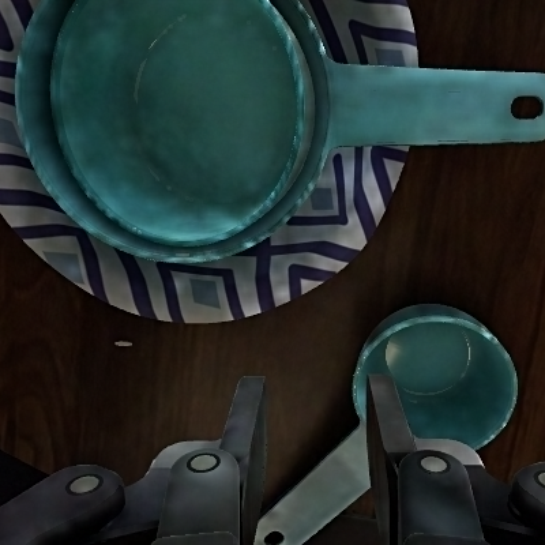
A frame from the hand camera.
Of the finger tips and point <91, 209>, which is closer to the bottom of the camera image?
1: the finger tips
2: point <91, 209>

1

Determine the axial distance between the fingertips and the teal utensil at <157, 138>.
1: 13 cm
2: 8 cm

2

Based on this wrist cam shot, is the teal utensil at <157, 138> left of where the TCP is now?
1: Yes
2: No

1

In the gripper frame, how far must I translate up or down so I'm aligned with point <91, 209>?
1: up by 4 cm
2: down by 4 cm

1

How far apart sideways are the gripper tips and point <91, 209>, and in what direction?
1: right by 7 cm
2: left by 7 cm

2

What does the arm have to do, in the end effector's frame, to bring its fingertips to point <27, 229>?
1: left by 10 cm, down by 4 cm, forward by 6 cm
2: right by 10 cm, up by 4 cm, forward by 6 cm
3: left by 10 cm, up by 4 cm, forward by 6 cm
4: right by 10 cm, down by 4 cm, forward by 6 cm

3

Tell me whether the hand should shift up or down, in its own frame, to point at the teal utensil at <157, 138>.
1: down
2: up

2

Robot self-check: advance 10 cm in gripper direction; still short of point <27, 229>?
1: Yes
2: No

2

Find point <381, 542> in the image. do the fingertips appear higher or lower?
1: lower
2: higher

2

